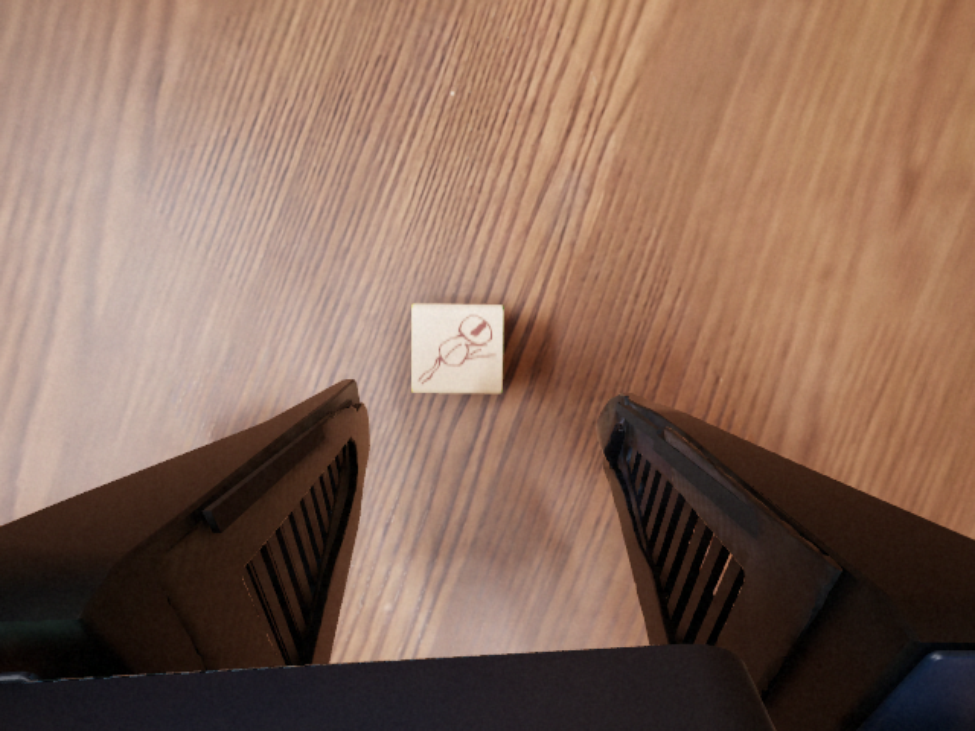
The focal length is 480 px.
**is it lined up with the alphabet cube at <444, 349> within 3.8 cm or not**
Yep

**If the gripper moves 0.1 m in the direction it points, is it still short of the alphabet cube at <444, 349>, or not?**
Nope

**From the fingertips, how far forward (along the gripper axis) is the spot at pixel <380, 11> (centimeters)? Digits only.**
12.7

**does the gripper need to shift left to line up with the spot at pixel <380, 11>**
Yep

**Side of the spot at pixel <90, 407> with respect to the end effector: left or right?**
left

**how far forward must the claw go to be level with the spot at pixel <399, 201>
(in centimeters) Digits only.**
9.5

